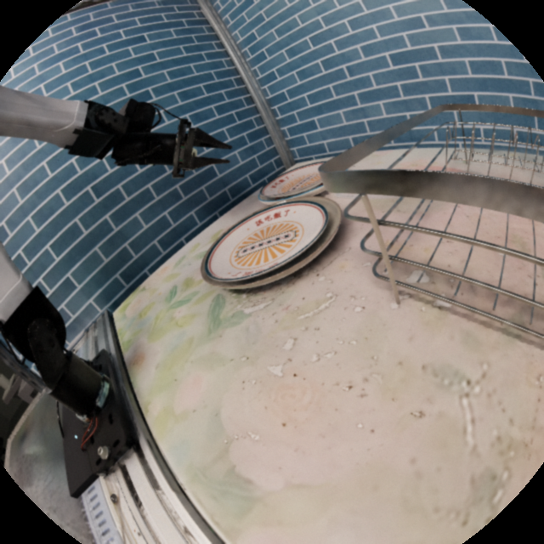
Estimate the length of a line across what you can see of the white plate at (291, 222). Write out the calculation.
Real size ~ 17.9 cm
Edge pixels: (205, 271), (327, 210)
Apparent size = sqrt((327 - 205)**2 + (271 - 210)**2) = 136 px
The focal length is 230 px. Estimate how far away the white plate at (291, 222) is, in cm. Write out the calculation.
Depth = focal length * real size / apparent size = 230 * 17.9 / 136 = 30.3 cm
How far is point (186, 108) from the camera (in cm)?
48.0
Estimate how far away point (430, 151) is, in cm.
38.2
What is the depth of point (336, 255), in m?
0.25
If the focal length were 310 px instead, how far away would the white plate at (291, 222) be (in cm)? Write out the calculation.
Depth = focal length * real size / apparent size = 310 * 17.9 / 136 = 40.8 cm
